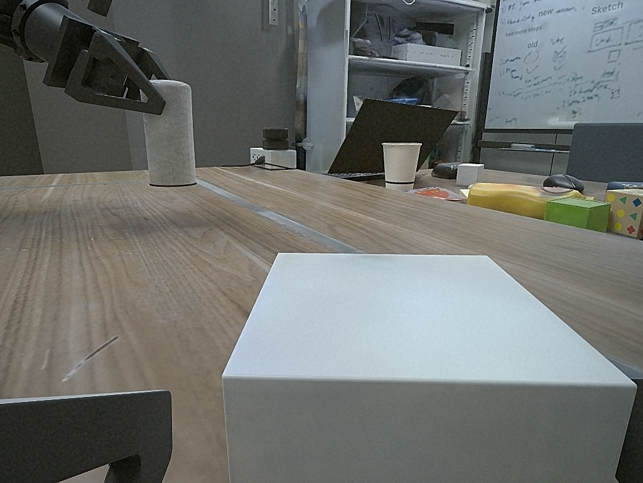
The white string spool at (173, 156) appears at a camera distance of 40.4 cm.
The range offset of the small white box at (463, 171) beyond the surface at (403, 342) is 93.0 cm.
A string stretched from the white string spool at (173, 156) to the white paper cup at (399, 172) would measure 58.7 cm.
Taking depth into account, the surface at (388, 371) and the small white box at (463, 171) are 102.0 cm apart.
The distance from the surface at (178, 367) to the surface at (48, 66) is 34.3 cm.
